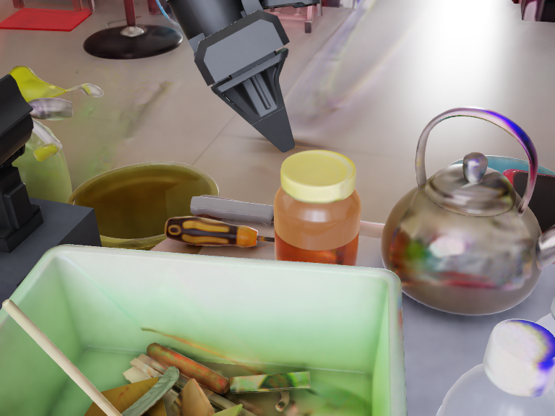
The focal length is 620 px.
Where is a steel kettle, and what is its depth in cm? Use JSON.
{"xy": [449, 248], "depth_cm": 59.4}
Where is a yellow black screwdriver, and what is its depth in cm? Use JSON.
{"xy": [196, 227], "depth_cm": 71.5}
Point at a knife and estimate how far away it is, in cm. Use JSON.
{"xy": [255, 214], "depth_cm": 76.8}
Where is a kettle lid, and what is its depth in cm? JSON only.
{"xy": [454, 192], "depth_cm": 60.3}
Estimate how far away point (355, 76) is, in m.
2.428
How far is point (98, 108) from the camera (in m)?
2.206
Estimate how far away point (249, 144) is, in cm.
195.9
